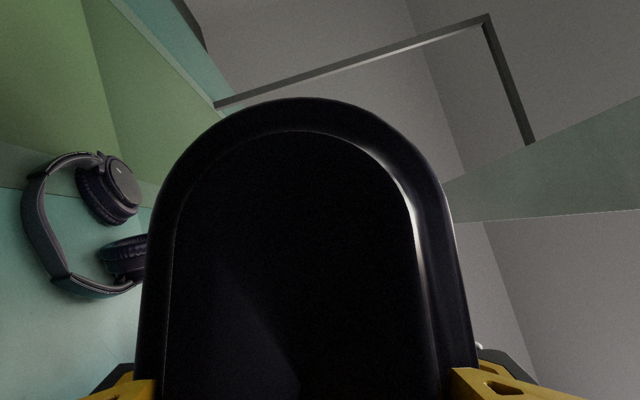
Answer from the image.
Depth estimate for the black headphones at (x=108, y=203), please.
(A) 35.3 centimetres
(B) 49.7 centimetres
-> (B) 49.7 centimetres
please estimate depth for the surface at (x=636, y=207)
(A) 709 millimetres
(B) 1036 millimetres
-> (B) 1036 millimetres
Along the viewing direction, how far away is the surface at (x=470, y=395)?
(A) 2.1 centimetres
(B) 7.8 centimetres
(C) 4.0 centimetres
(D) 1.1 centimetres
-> (B) 7.8 centimetres
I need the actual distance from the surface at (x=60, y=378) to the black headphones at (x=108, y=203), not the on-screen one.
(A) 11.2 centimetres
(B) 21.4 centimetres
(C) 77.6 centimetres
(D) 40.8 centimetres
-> (B) 21.4 centimetres
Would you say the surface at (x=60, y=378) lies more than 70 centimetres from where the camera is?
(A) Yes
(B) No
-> (B) No
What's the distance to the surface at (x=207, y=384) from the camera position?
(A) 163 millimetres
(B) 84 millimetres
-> (B) 84 millimetres
